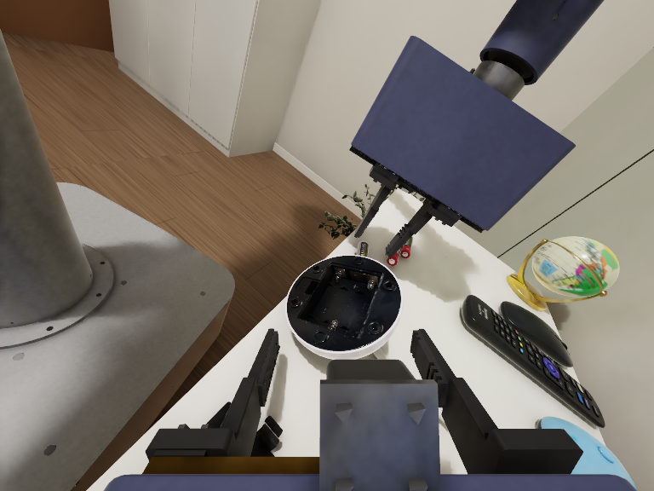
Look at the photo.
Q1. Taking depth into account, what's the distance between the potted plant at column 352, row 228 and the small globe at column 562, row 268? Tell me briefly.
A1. About 0.50 m.

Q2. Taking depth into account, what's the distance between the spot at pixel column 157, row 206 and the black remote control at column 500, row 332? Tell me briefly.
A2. About 1.35 m.

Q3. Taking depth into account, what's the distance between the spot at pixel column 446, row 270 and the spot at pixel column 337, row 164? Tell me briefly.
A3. About 1.61 m.

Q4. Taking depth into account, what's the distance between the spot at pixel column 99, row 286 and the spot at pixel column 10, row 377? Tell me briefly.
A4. About 0.18 m.

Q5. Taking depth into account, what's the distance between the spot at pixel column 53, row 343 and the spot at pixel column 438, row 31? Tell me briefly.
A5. About 1.90 m.

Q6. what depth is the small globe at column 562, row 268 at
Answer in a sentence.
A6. It's 0.37 m away.

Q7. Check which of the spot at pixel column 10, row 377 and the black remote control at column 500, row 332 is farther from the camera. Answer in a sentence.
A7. The more distant is the spot at pixel column 10, row 377.

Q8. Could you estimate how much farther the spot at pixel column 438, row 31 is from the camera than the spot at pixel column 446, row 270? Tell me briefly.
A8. Looks like 0.88 m.

